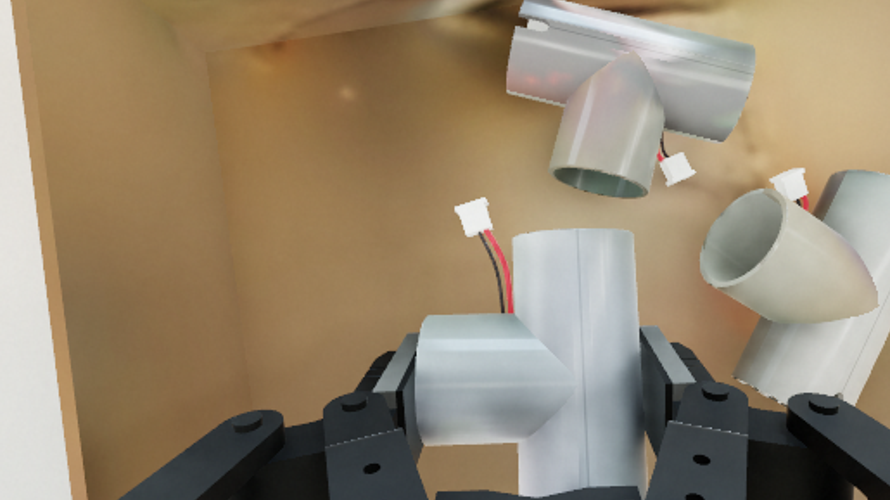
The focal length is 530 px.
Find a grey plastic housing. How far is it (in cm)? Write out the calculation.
Location: (486, 371)
Edges: (418, 344), (639, 350)
Span in the image = √((639 - 418)² + (350 - 344)²) = 221 px
Physical span ≈ 5.4 cm
Depth = focal length · physical span / span in the image = 530 · 5.4 / 221 = 13.0 cm
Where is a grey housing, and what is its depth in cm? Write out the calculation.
Location: (839, 317)
Edges: (750, 385), (851, 169)
Span in the image = √((851 - 750)² + (385 - 169)²) = 238 px
Physical span ≈ 7.2 cm
Depth = focal length · physical span / span in the image = 530 · 7.2 / 238 = 16.0 cm
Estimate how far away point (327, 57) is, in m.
0.195
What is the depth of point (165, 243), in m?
0.150
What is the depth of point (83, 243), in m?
0.122
